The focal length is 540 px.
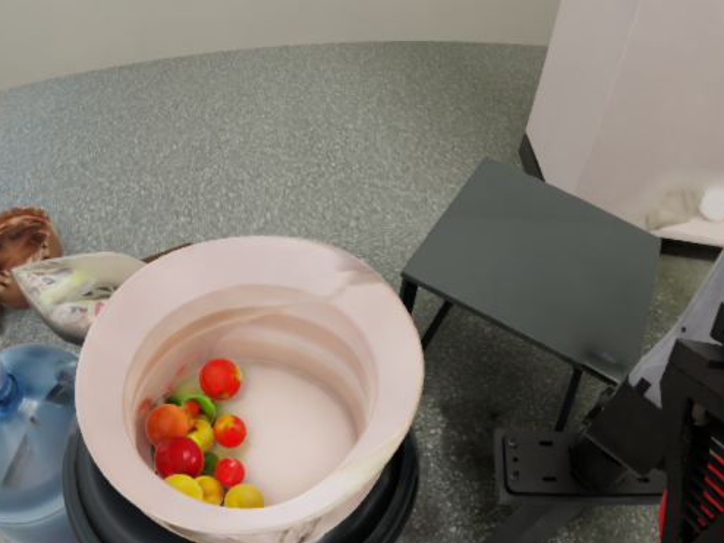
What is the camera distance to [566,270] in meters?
0.720

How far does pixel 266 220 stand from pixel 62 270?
1.990 feet

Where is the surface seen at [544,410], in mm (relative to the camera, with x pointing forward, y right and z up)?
(993, 356, -268)

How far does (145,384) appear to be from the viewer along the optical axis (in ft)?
1.078

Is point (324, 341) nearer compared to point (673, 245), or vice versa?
point (324, 341)

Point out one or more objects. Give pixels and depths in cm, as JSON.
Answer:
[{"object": "dark red ball", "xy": [181, 451], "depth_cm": 30.6}]

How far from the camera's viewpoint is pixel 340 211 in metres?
1.369

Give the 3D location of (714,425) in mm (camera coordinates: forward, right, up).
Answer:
(151, 119, -50)

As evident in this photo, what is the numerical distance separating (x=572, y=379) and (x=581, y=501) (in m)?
0.584

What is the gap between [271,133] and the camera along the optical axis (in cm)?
161.8

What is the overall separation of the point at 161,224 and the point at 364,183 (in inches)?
21.44

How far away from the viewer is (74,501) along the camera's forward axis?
411 millimetres

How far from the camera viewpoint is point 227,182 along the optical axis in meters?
1.431

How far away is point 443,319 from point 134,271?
2.055 feet

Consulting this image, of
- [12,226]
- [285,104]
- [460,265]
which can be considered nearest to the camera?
[460,265]

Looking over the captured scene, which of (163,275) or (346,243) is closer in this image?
(163,275)

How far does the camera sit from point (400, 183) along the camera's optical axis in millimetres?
1473

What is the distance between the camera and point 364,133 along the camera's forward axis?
1647 millimetres
